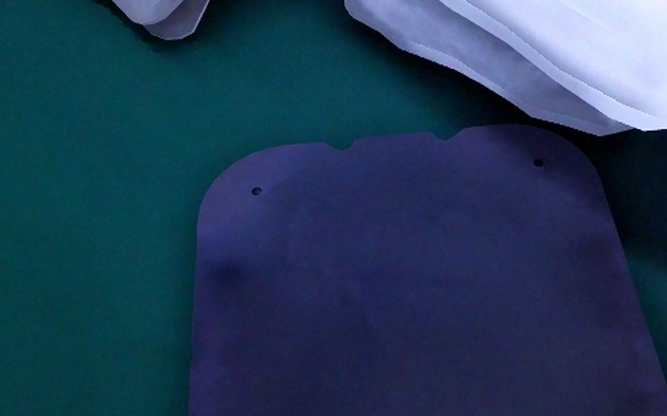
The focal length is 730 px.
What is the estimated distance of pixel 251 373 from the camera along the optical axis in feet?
0.432

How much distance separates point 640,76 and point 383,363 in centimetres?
6.5

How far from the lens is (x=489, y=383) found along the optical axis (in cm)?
12.5

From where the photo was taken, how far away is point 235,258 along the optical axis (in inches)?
5.74

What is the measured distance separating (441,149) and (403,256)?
0.028m

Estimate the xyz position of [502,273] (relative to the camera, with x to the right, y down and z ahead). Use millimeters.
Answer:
(33, 13, 138)

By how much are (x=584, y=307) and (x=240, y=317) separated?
6.5cm

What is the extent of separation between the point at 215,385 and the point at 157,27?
0.100m

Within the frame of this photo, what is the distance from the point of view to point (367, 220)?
5.82 inches

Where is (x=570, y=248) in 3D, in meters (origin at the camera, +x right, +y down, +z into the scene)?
(0.047, 0.008, 0.139)

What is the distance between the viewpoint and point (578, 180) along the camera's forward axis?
0.148 meters

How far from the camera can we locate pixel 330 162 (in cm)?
15.7

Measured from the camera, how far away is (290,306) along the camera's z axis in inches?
5.45

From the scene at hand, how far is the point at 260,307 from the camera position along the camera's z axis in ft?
0.456

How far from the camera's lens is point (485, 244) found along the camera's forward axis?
0.142 m

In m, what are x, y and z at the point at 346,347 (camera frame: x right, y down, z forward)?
(0.002, 0.026, 0.132)

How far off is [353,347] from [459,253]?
0.028 meters
